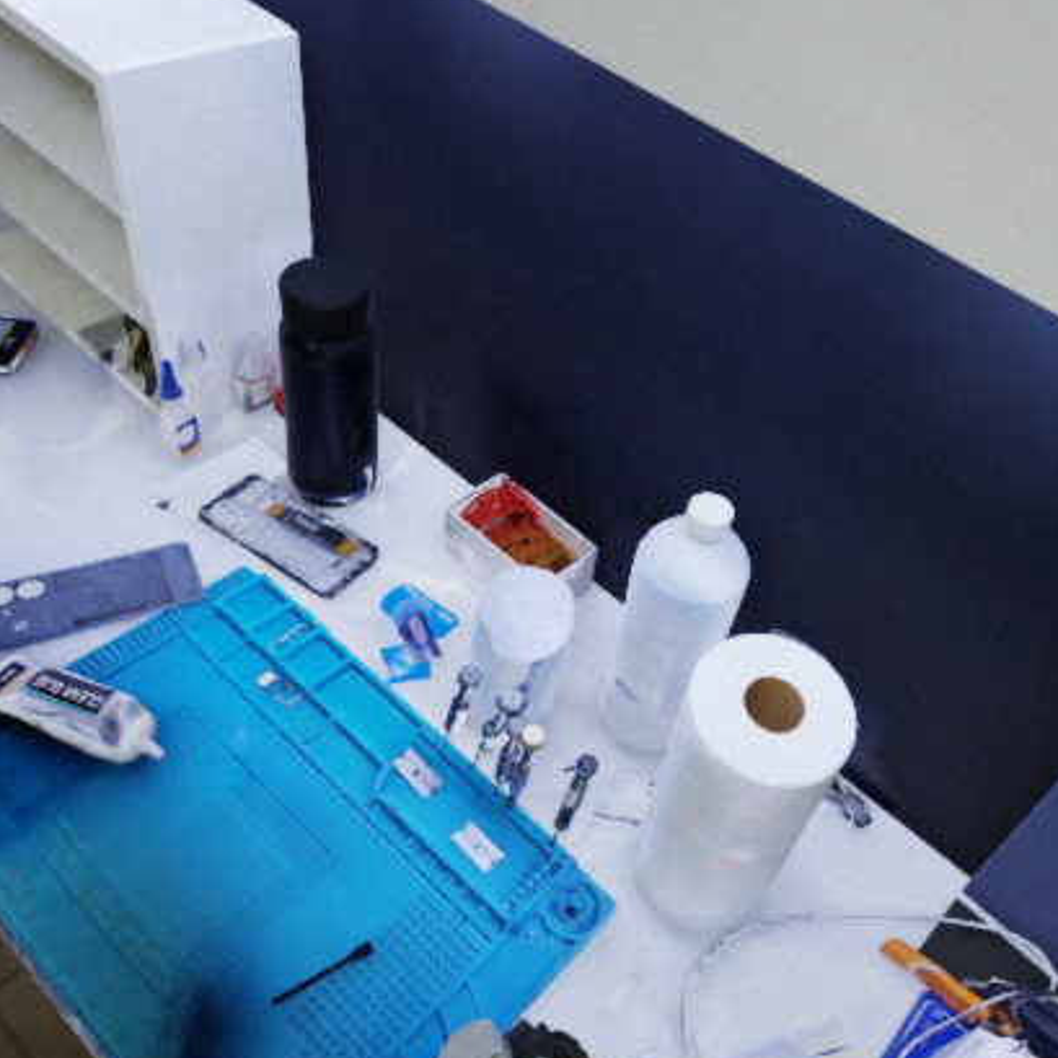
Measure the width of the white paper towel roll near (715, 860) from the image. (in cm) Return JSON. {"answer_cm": 10.2}
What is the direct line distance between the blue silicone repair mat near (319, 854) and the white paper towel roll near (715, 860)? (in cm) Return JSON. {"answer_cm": 29.9}
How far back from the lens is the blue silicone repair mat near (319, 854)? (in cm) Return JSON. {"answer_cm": 75.8}
